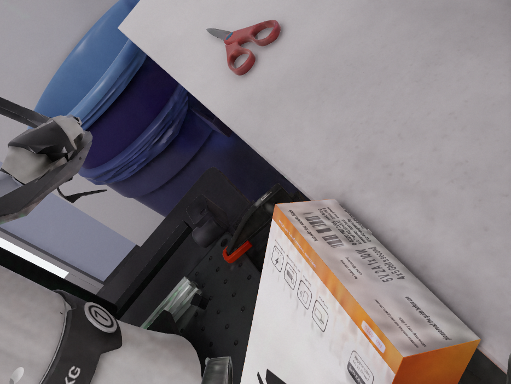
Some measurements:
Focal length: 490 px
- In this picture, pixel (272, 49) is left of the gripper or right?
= left
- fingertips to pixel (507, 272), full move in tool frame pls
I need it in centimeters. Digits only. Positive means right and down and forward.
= [8.2, -1.6, 6.9]
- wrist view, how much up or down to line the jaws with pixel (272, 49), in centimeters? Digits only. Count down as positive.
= -17.2
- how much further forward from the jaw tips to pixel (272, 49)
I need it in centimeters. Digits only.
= 36.2
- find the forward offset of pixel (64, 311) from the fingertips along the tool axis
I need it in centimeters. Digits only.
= 21.4
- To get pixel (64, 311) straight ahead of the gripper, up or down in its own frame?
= down
